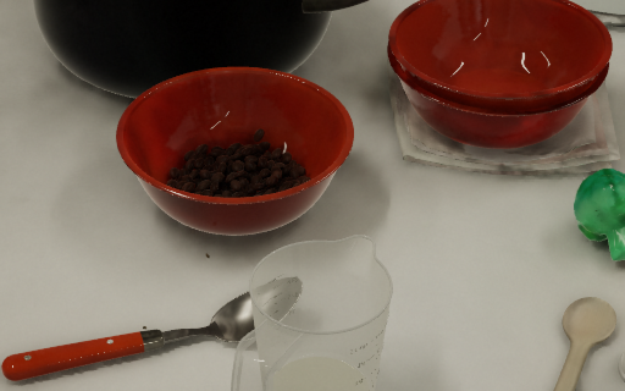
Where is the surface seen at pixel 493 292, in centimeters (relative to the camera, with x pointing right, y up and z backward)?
(11.9, -6.4, -102.9)

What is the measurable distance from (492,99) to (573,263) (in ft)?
0.420

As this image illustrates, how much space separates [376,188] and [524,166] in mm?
109

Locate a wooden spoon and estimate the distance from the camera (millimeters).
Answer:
[592,312], 1010 millimeters

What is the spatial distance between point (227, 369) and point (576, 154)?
323mm

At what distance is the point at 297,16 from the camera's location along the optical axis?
3.871 feet

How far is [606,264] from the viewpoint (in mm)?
1054

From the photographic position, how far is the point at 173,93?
1127 mm

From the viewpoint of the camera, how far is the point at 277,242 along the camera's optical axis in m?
1.068

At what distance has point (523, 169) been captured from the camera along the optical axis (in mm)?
1130

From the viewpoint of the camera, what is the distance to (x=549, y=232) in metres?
1.080

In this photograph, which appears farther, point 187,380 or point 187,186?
point 187,186

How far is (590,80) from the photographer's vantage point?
3.656 feet

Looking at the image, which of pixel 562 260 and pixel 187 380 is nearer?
pixel 187 380

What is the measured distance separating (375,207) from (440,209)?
0.045 metres

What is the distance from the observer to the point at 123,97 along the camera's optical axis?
1209mm

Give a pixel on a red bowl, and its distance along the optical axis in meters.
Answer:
(287,117), 1.138 meters

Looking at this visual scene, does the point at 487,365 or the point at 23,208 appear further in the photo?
the point at 23,208

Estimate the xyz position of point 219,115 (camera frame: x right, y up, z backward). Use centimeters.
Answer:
(-6.8, 5.8, -114.5)

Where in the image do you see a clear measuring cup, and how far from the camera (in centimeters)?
(339,326), 96.3 centimeters
